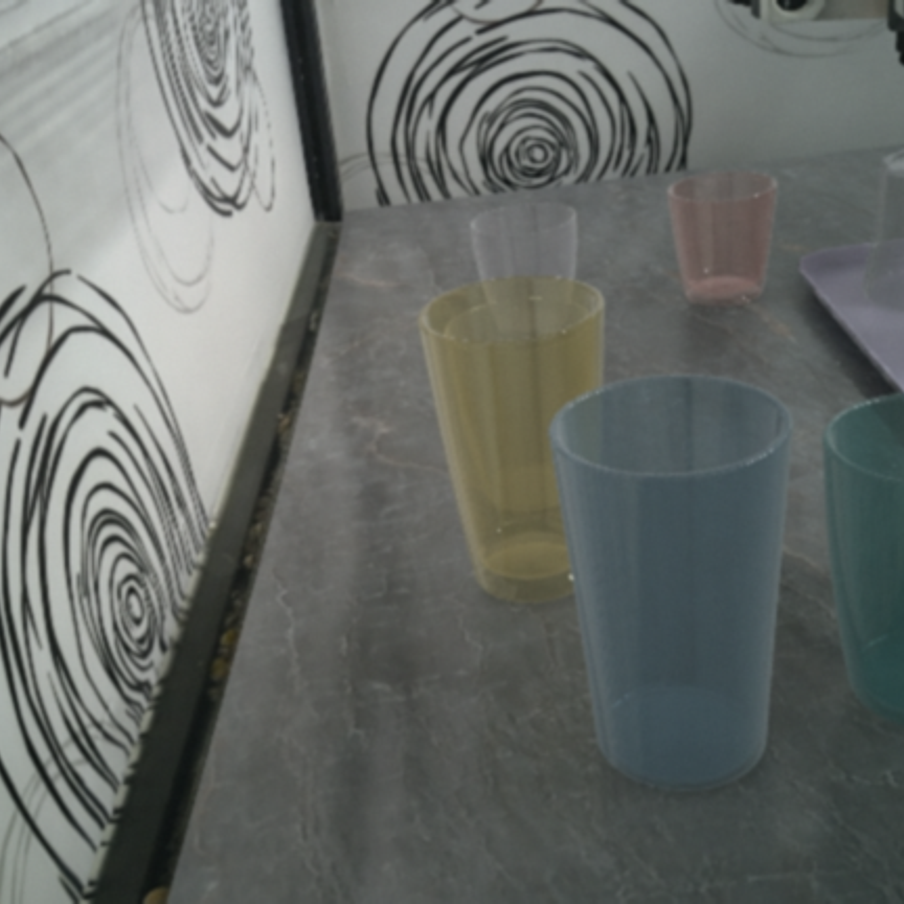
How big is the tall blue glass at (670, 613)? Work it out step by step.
Real size ≈ 15.7 cm
Opposite edges: (670, 375), (670, 788)
Apparent size = 788 - 375 = 413 px
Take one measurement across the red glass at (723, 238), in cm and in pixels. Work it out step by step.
Real size ≈ 6.4 cm
Opposite edges: (674, 238), (770, 238)
Apparent size = 770 - 674 = 96 px
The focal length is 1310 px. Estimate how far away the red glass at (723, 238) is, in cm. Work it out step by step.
Depth = focal length · real size / apparent size = 1310 · 6.4 / 96 = 87.3 cm
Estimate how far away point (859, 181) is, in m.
1.135
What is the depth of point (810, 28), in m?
1.236
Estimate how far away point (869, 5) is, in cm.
76.7
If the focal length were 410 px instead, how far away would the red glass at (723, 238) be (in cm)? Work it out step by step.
Depth = focal length · real size / apparent size = 410 · 6.4 / 96 = 27.3 cm
